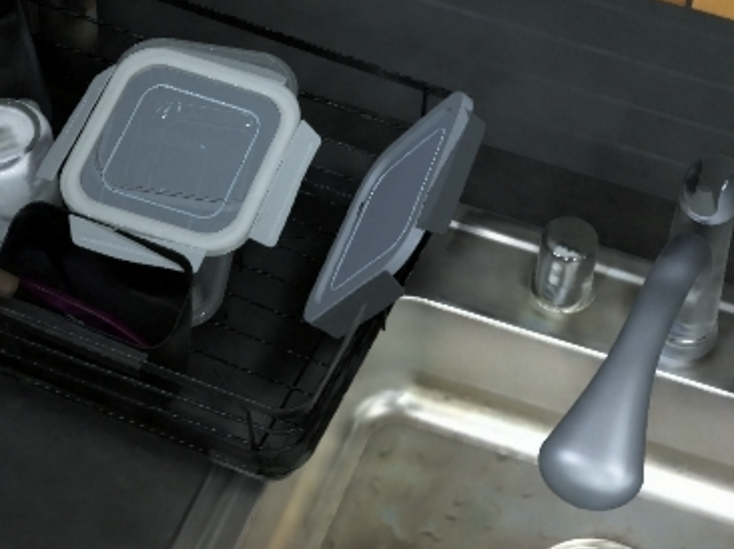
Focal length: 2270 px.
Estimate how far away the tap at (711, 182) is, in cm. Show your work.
Actual size ~ 4.9 cm
Edges: (702, 222), (719, 154)
Size in pixels = sqrt((719 - 702)**2 + (222 - 154)**2) = 70 px
Distance = focal length * actual size / size in pixels = 2270 * 4.9 / 70 = 158.9 cm
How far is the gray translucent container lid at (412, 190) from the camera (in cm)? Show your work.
Actual size ~ 18.9 cm
Edges: (338, 338), (462, 92)
Size in pixels = sqrt((462 - 338)**2 + (338 - 92)**2) = 275 px
Distance = focal length * actual size / size in pixels = 2270 * 18.9 / 275 = 156.0 cm
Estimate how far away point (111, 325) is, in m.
1.533
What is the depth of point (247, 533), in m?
1.552
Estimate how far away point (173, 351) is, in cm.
149.9
